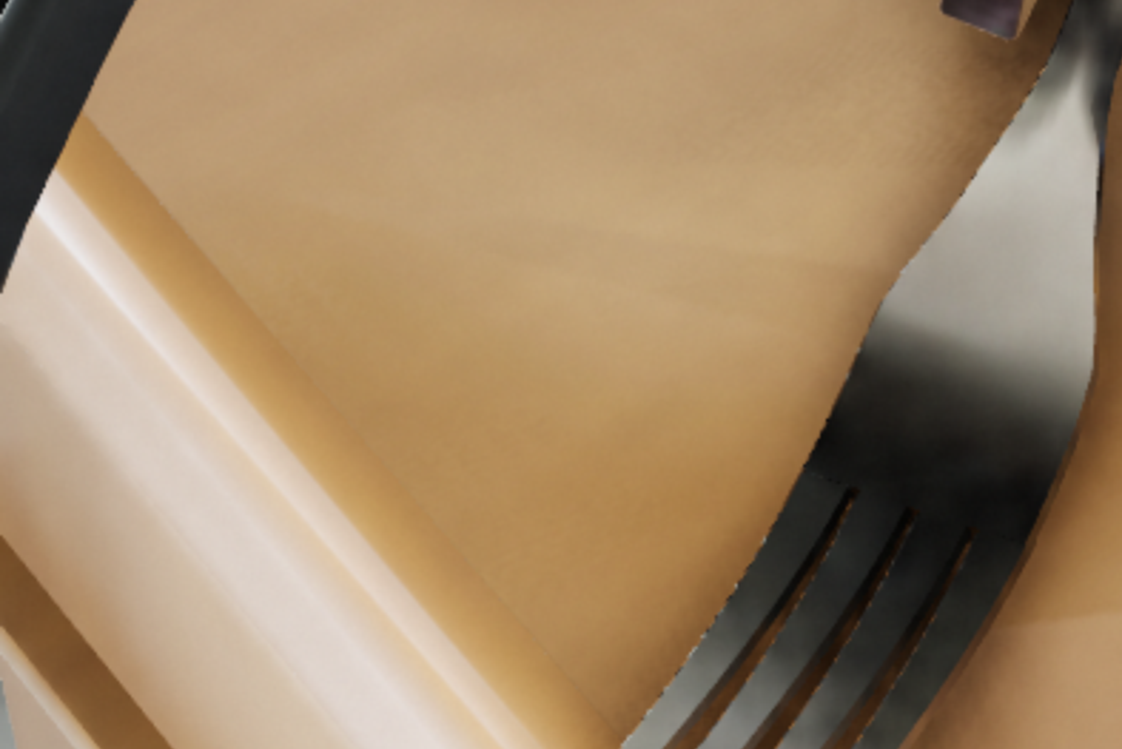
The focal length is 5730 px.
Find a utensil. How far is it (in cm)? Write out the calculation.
Pixel: (1009, 317)
Endpoints: (894, 282), (1092, 398)
Size in the image = √((1092 − 894)² + (398 − 282)²) = 229 px
Actual size ≈ 1.9 cm
Depth = focal length × actual size ÷ size in the image = 5730 × 1.9 ÷ 229 = 47.5 cm
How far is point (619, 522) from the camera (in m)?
0.467
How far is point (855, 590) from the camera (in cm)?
45.8
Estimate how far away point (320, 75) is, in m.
0.493
